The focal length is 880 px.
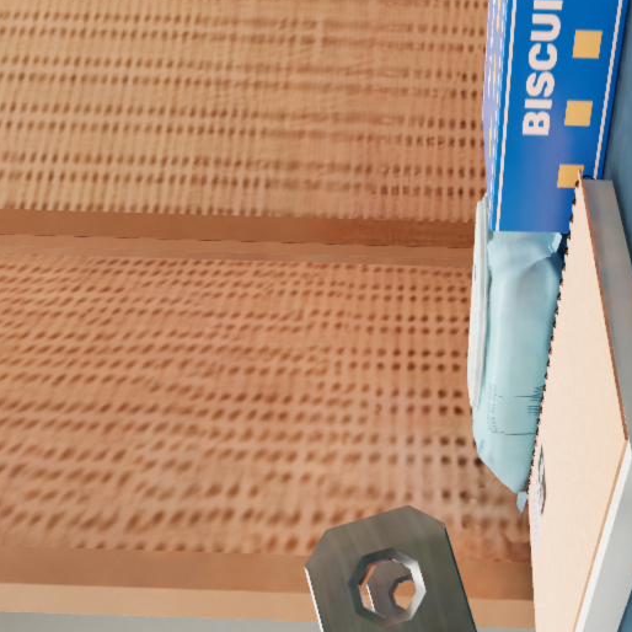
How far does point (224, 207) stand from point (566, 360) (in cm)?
63.6

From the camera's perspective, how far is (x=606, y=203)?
0.329 meters

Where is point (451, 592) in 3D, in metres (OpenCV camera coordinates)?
(0.019, 0.037, 0.114)

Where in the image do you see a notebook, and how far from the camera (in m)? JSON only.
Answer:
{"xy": [611, 450], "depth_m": 0.255}

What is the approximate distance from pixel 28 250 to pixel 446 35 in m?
0.509

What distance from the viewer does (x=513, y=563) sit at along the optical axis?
474mm

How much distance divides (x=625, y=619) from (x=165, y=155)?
2.598 ft

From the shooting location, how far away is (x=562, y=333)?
1.206 feet

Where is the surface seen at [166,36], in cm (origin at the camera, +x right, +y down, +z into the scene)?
(-16.1, -31.2, 104.9)

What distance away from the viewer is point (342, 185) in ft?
3.089

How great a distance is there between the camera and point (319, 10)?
104.3 cm

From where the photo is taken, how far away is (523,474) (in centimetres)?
48.9

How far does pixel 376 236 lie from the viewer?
90.2 cm

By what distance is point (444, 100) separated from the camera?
38.30 inches

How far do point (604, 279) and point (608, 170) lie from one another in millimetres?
80
